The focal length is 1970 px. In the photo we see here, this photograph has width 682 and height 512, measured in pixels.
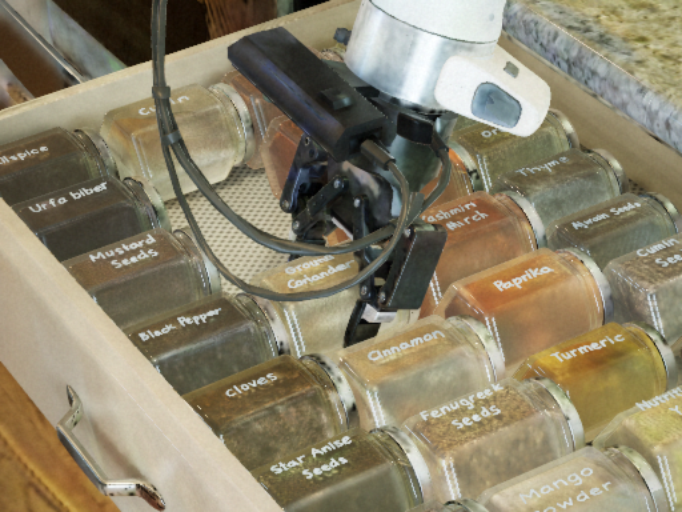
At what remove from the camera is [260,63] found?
1.20 meters

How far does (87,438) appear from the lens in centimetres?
123.6

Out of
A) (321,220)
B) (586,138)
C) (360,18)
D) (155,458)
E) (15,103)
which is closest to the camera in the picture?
(155,458)

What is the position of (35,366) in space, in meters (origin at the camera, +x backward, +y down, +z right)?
(-1.283, 0.072, -0.199)

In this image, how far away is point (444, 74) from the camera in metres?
1.19

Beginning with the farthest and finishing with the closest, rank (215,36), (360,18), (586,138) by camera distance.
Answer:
(215,36) > (586,138) > (360,18)

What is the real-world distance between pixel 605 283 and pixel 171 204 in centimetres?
35.7

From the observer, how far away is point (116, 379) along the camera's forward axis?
1.15 meters

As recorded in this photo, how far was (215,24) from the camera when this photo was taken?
1.69 metres

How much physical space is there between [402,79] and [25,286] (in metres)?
0.27

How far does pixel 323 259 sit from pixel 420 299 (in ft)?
0.27

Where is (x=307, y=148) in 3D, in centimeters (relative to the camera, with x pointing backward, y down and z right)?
(-130.4, -7.1, -2.3)

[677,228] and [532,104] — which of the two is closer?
[532,104]

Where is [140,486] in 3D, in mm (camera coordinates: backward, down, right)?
(-1156, 135, -118)

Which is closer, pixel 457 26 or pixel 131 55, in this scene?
pixel 457 26

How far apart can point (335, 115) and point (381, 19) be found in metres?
0.08

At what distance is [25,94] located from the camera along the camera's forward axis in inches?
78.95

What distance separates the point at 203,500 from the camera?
3.566 feet

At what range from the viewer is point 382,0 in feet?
3.91

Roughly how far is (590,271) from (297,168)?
0.20 meters

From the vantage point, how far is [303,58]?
47.19 inches

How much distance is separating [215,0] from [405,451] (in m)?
0.65
